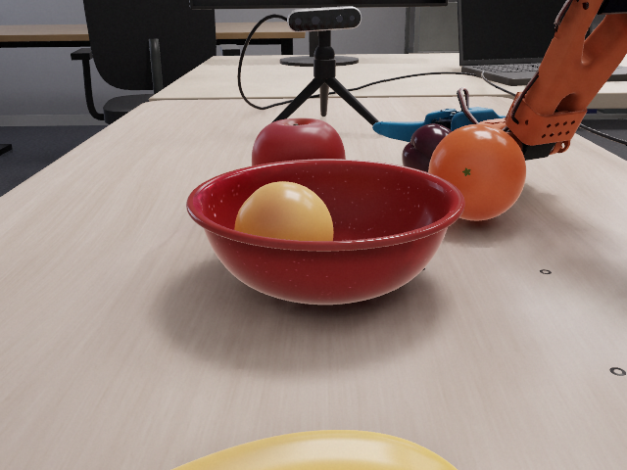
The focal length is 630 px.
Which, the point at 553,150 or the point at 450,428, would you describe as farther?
the point at 553,150

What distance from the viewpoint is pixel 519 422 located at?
26.0cm

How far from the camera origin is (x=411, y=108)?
95.4cm

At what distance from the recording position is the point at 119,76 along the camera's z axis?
2.371m

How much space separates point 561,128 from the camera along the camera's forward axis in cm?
49.8

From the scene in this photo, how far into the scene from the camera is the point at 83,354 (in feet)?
1.024

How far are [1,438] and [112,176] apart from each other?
1.292 ft

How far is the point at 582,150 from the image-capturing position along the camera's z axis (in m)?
0.695

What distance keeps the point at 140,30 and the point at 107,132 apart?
1.657m

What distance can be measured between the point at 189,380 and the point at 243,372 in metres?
0.025

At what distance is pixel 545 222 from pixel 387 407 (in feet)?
0.886

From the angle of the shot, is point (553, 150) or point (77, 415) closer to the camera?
point (77, 415)

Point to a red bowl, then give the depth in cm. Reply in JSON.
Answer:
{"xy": [406, 224], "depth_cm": 42.1}

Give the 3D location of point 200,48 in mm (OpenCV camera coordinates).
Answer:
(-428, -706, 2372)

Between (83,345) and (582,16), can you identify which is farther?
(582,16)

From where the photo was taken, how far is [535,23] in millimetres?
1372

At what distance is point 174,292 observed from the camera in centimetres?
37.6

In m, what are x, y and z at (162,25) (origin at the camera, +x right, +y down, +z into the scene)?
(-0.557, -0.770, 2.308)
